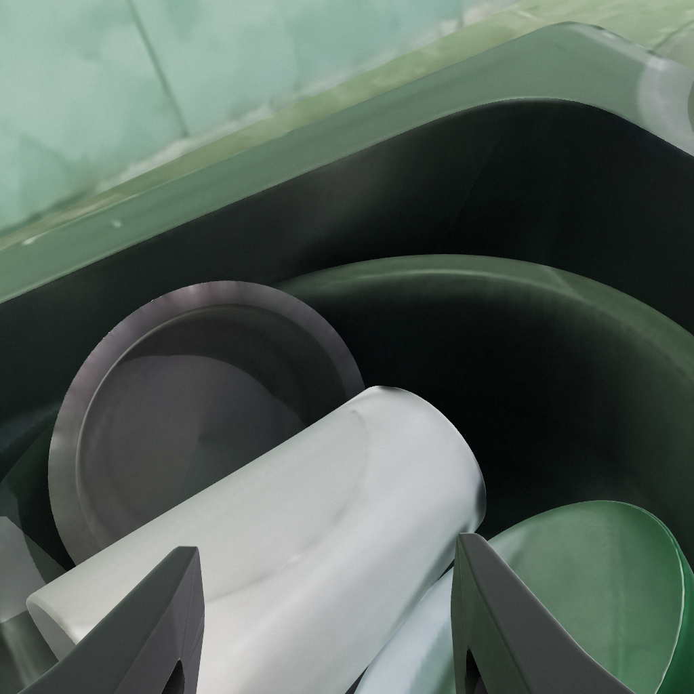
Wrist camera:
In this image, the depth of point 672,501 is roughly 354 millimetres.
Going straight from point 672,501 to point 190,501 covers 203 millimetres.
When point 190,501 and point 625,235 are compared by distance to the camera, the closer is point 190,501.
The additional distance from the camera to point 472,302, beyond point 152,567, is 108 millimetres.
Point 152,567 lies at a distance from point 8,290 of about 178 millimetres.
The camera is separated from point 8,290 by 406 millimetres.
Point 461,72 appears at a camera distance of 450 millimetres.
